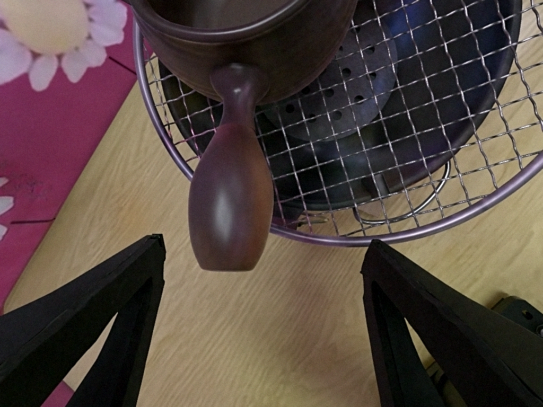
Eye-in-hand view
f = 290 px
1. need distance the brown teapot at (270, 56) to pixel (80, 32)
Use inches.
11.7 inches
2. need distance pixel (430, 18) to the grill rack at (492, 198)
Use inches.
6.1 inches
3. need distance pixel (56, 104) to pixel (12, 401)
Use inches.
14.4 inches
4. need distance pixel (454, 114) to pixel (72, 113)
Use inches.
15.3 inches
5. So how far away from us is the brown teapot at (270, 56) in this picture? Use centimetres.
11.3 centimetres
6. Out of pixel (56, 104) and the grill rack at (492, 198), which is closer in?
the grill rack at (492, 198)
